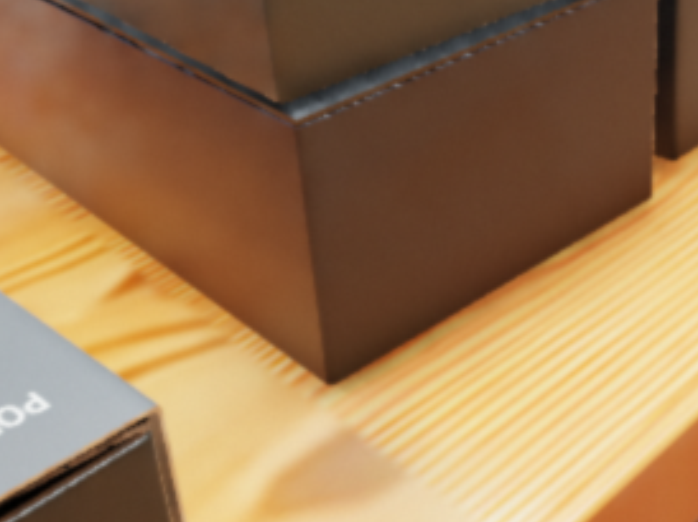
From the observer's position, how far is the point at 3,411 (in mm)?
150

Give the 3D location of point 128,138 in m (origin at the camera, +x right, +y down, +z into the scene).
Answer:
(-0.048, -0.027, 0.274)

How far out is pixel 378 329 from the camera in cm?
24.5

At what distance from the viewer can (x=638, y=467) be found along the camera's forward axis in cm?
21.6

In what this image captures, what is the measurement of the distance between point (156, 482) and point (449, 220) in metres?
0.109

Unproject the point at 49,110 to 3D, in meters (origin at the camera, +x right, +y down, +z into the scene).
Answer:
(-0.073, -0.037, 0.307)

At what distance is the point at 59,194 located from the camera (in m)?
0.325

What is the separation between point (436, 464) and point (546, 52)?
8.5 centimetres

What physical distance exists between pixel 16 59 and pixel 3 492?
195 mm

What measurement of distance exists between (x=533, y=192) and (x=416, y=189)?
0.035m

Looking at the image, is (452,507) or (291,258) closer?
(452,507)

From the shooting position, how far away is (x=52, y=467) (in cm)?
14.1

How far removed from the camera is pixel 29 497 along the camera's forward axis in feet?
0.477

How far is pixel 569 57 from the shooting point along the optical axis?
25.0 cm

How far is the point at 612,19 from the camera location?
0.254 m
